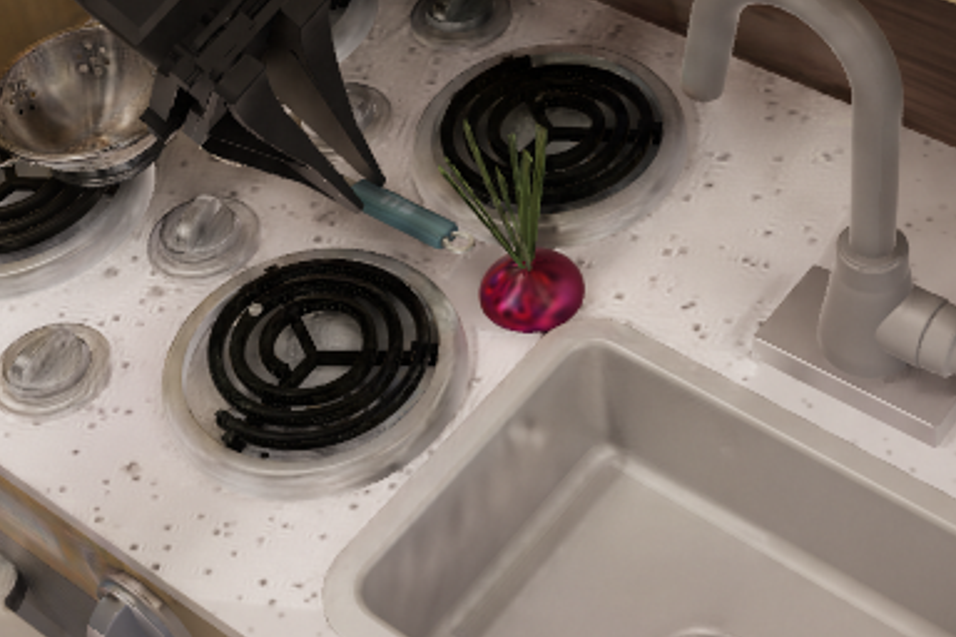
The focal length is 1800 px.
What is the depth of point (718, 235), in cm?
83.4
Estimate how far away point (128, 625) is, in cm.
76.2
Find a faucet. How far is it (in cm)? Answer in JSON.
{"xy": [877, 145], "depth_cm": 67.1}
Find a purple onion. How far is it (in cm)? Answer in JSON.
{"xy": [519, 302], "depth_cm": 79.5}
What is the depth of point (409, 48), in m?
0.946
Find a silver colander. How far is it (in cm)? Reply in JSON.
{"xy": [85, 118], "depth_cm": 88.8}
